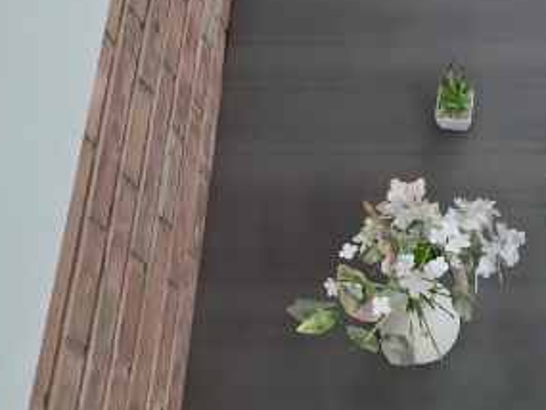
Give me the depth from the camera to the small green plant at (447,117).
Roughly 120.9 centimeters.
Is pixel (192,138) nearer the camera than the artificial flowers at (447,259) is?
No.
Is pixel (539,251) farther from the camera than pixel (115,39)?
Yes.
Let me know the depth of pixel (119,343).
Roughly 99.3 centimeters.
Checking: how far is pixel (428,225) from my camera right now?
Roughly 91.7 centimeters.
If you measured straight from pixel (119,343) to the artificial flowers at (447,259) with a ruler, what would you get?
Roughly 37.2 centimeters.
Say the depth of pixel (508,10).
Roughly 130.1 centimeters.
